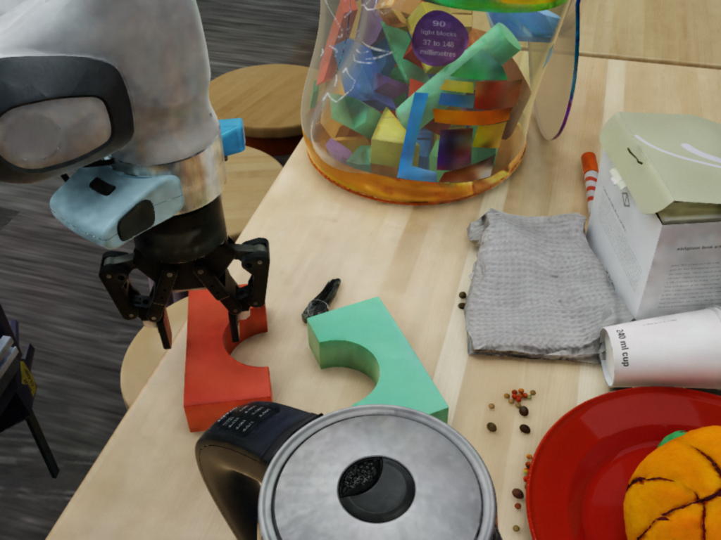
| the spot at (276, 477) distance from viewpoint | 402 mm |
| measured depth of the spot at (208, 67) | 545 mm |
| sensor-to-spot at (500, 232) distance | 829 mm |
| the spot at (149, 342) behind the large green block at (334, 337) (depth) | 488 mm |
